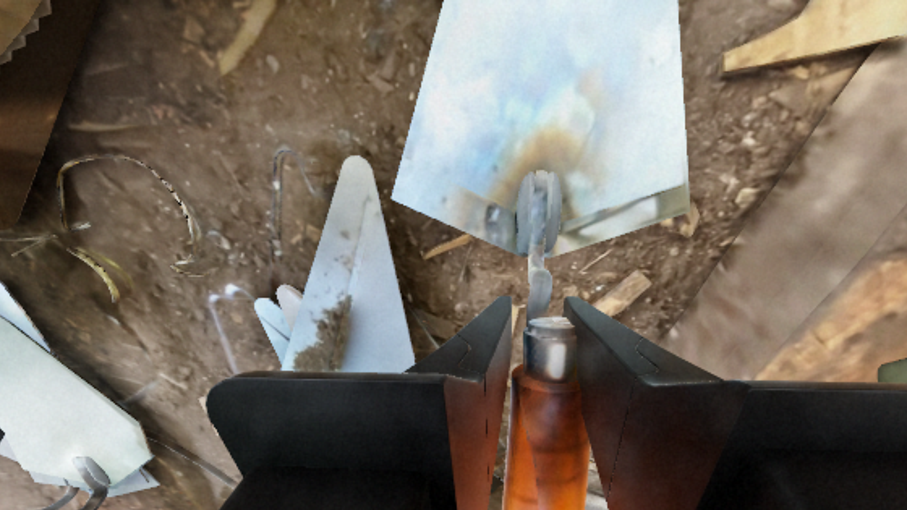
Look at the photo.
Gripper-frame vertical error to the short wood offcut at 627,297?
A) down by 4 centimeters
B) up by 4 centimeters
A)

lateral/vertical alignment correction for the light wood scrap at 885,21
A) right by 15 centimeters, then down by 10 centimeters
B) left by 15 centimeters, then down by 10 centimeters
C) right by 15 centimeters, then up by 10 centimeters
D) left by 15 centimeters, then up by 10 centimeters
C)

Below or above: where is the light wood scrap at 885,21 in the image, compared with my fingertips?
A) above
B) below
A)

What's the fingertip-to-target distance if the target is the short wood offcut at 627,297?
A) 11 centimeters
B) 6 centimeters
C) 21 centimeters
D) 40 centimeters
A)

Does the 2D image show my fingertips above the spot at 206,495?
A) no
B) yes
B)

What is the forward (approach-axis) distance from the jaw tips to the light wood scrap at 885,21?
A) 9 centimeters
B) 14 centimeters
A)

